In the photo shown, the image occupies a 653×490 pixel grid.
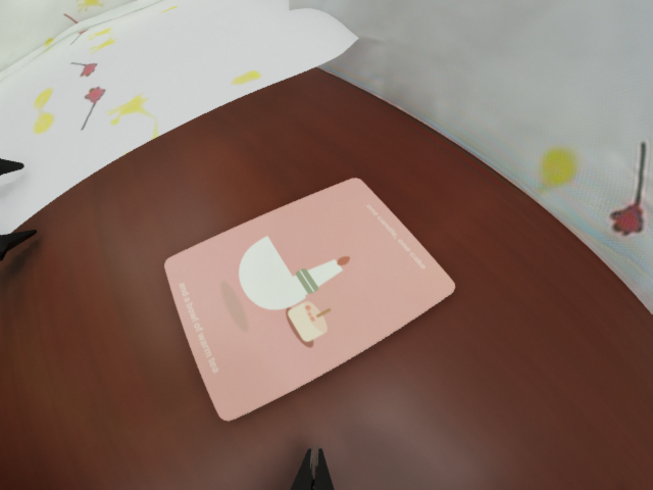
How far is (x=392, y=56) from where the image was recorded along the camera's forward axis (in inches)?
9.04

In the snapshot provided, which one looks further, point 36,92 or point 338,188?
point 36,92

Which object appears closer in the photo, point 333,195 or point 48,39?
point 333,195

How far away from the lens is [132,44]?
0.265m

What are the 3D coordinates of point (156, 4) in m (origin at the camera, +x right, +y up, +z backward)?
(-0.267, 0.378, -0.343)

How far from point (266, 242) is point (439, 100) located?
0.593ft

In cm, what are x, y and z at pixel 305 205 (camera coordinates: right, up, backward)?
(-1.3, 2.4, -18.9)

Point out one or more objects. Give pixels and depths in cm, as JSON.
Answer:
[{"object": "pink card", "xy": [359, 262], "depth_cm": 16.5}]

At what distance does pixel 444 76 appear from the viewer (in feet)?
0.677

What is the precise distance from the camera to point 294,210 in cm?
18.6

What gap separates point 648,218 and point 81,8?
27.67 inches

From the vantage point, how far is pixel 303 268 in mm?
163

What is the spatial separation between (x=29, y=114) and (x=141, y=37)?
15.9 centimetres

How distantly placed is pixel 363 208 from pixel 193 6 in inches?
15.08

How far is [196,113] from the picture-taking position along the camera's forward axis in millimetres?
215

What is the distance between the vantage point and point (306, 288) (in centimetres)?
15.6

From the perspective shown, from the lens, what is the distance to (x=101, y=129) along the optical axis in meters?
0.202

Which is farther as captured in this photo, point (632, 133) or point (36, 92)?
point (36, 92)
